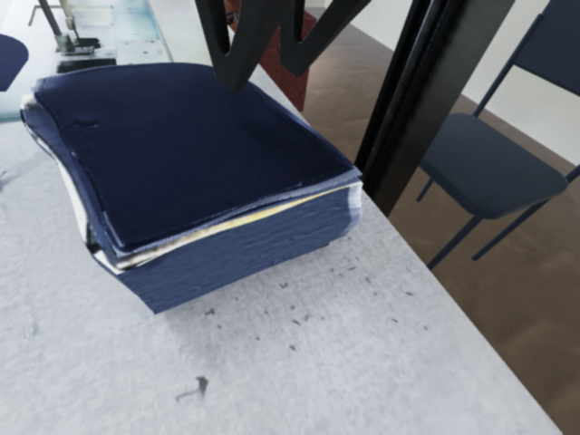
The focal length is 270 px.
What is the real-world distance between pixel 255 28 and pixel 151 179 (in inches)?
2.62

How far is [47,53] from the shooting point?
12.17 inches

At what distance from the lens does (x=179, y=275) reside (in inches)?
4.37

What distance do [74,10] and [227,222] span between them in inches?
20.90

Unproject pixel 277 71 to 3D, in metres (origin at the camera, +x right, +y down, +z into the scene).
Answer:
(-0.036, -0.426, 0.795)

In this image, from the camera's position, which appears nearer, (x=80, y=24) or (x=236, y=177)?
(x=236, y=177)

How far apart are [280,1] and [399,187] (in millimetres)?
659

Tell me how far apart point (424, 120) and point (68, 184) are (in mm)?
570

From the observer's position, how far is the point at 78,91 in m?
0.142

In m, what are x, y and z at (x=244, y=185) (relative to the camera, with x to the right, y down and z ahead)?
(-0.019, -0.013, 0.111)

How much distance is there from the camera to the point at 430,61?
43.6 centimetres

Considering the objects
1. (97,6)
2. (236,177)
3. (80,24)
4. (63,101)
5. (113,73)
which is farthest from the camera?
(97,6)

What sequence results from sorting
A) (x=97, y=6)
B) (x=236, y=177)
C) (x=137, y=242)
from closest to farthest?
1. (x=137, y=242)
2. (x=236, y=177)
3. (x=97, y=6)

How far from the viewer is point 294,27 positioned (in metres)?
0.136

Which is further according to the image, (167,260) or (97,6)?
(97,6)

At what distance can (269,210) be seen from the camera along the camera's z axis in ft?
0.368

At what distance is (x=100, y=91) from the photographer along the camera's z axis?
0.144m

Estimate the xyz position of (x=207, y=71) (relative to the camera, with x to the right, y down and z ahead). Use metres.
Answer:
(-0.052, -0.093, 0.173)

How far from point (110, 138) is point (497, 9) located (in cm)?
55.0

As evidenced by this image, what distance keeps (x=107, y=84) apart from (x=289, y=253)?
0.136m

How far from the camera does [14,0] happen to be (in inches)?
15.78

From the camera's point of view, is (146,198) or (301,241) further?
(301,241)

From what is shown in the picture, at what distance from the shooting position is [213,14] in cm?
10.3
